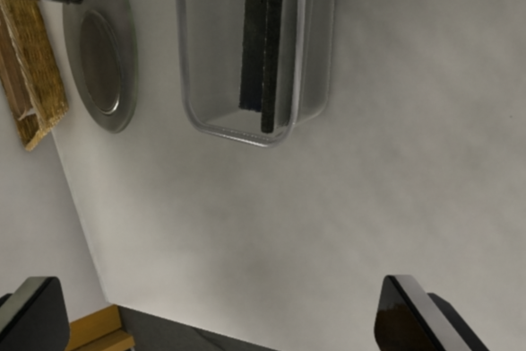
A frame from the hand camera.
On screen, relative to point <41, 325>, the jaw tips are higher.
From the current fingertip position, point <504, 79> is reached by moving 13.2 centimeters right, 4.8 centimeters up and 9.6 centimeters forward.
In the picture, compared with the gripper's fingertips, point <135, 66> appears higher.
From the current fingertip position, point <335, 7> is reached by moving 6.5 centimeters right, 8.3 centimeters up and 17.4 centimeters forward.
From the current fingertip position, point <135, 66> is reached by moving 11.3 centimeters left, 3.9 centimeters up and 37.1 centimeters forward.
